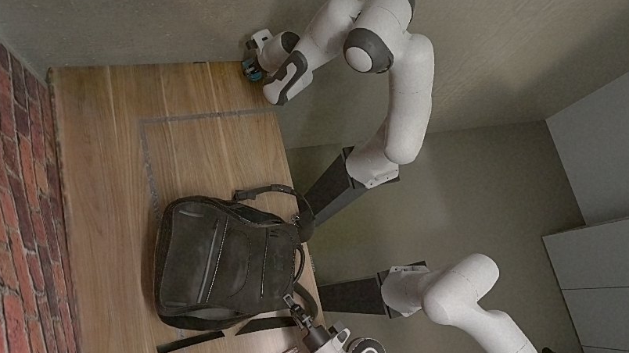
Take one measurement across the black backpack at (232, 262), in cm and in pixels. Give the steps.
Physical size ≈ 39.1 cm
Opposite edges: (224, 200), (241, 322)
Size in the image = √((241 - 224)² + (322 - 200)²) = 123 px
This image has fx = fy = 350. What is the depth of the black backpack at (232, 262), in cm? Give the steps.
Distance from the camera = focal length · physical size / size in the image = 350 · 39.1 / 123 = 111.3 cm
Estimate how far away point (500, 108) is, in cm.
246.8
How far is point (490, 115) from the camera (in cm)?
254.0
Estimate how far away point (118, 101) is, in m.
1.20
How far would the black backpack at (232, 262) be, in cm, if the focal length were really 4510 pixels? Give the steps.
Distance from the camera = focal length · physical size / size in the image = 4510 · 39.1 / 123 = 1433.7 cm
